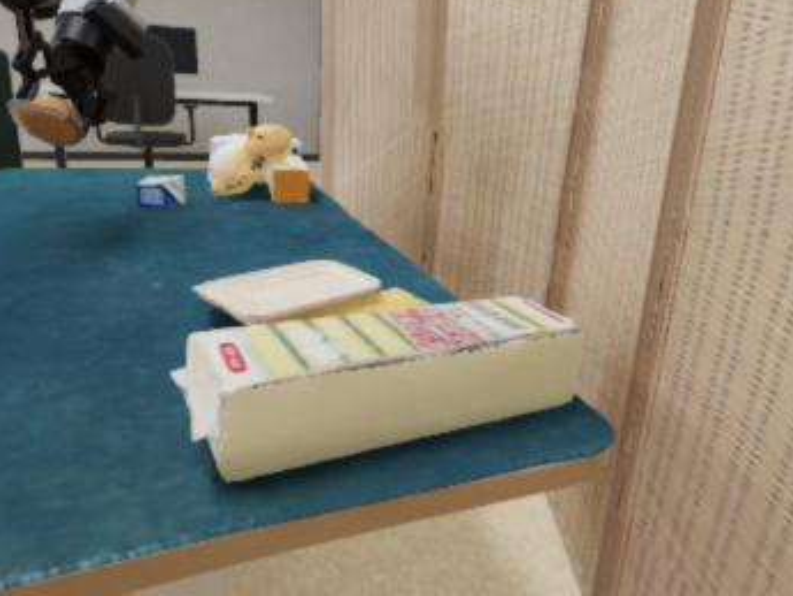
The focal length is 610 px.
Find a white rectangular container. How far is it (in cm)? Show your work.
Location: (274, 293)
Endpoints: (213, 305), (370, 273)
Apparent size = sqrt((370 - 213)^2 + (305 - 273)^2) = 160 px
Real size: about 19.3 cm
Distance = focal length * real size / apparent size = 610 * 19.3 / 160 = 73.6 cm
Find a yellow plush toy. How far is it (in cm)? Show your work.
Location: (231, 169)
Endpoints: (211, 186), (282, 128)
Apparent size = sqrt((282 - 211)^2 + (186 - 128)^2) = 92 px
Real size: about 19.4 cm
Distance = focal length * real size / apparent size = 610 * 19.4 / 92 = 128.6 cm
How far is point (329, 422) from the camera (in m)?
0.428
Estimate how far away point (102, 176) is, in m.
1.428
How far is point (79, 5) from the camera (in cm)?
88.0
